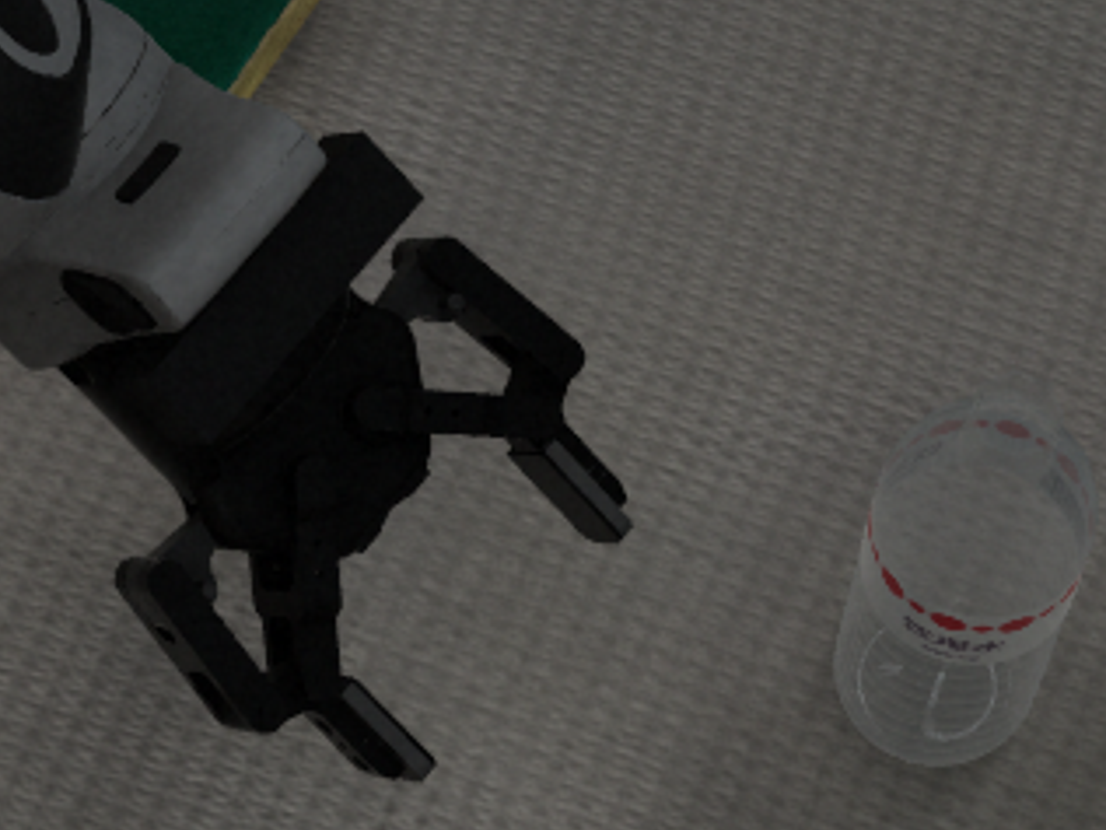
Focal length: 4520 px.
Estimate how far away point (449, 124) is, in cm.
154.2
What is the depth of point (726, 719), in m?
1.456
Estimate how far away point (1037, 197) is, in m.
1.523
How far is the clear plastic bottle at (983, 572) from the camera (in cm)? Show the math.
True span: about 6.3 cm
Endpoints: (865, 533), (1070, 602)
Apparent span = sqrt((1070 - 865)^2 + (602 - 533)^2) = 216 px
Depth = focal length * true span / apparent span = 4520 * 6.3 / 216 = 131.8 cm
